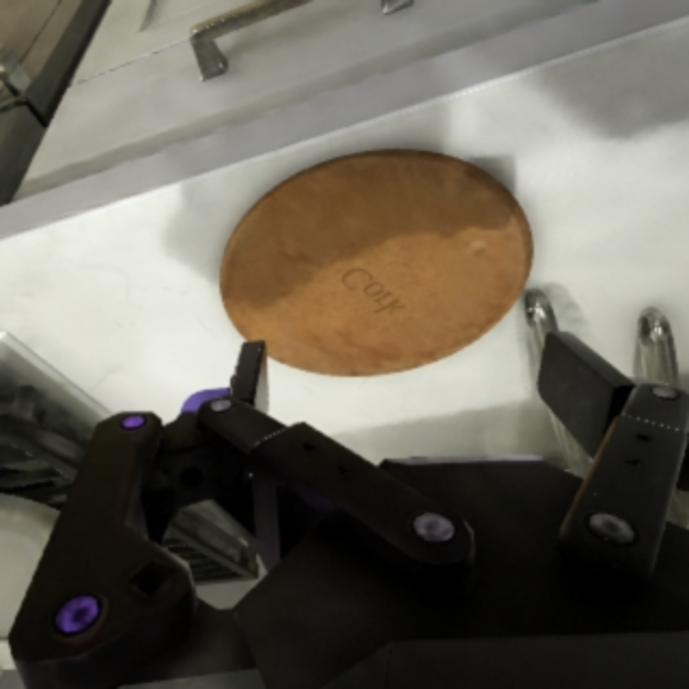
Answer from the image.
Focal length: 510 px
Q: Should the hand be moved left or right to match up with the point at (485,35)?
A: right
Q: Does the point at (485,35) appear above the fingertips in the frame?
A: yes
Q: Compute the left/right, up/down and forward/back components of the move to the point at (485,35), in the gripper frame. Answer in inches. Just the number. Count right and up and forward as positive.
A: [2.7, 4.4, 6.6]
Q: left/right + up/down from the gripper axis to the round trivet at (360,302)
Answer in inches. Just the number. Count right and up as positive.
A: [0.2, -1.4]
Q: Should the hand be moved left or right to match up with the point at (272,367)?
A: left
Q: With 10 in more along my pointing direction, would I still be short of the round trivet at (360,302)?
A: no
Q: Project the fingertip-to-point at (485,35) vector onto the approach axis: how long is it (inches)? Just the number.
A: 6.6
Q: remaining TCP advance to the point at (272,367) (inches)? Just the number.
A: 7.3
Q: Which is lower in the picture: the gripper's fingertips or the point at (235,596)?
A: the point at (235,596)
